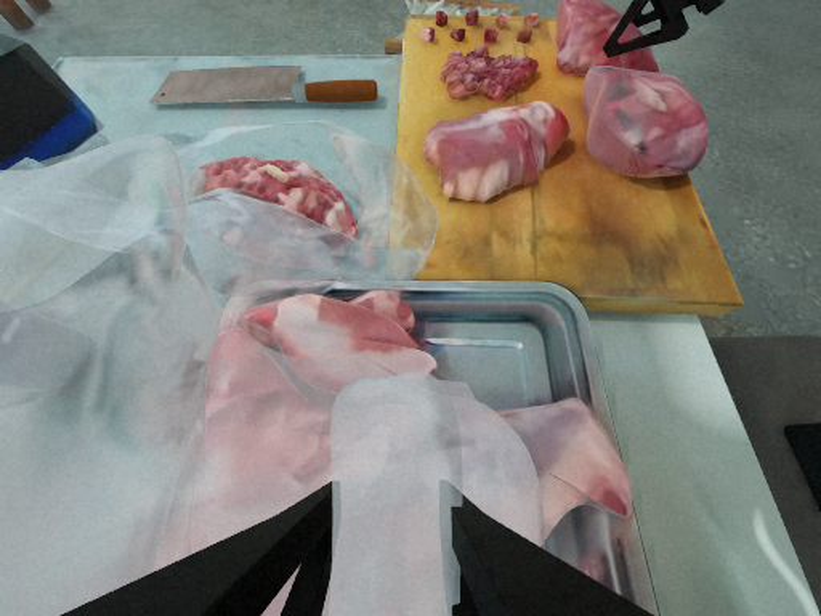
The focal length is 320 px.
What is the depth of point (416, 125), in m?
0.382
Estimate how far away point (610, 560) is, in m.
0.212
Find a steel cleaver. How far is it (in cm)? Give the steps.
Location: (283, 77)
Endpoints: (160, 85), (376, 83)
Span in the image = sqrt((376 - 160)^2 + (85 - 83)^2) = 216 px
Real span ≈ 30.6 cm
Distance from the camera = focal length * real span / span in the image = 320 * 30.6 / 216 = 45.3 cm
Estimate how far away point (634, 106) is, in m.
0.314
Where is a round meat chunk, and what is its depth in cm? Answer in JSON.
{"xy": [663, 121], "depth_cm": 31.4}
